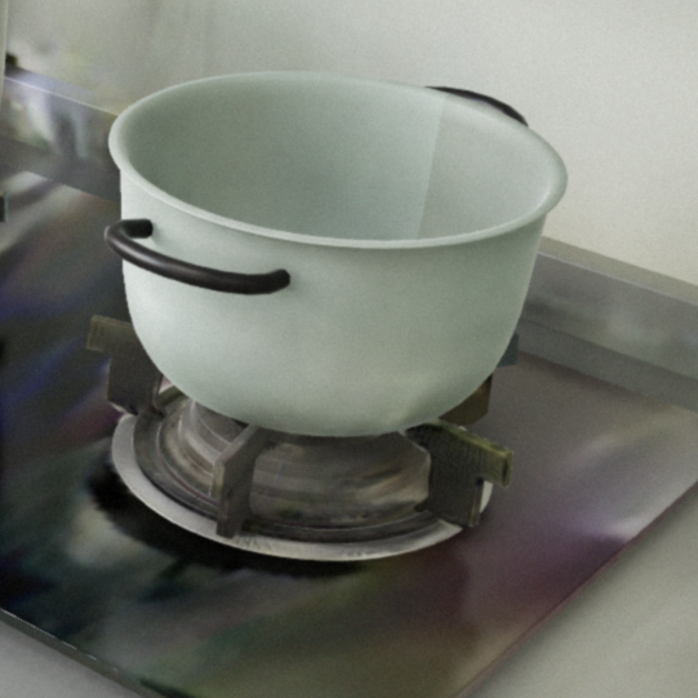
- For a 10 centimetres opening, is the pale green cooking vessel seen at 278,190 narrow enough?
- no
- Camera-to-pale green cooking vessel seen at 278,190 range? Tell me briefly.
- Depth: 105 centimetres.
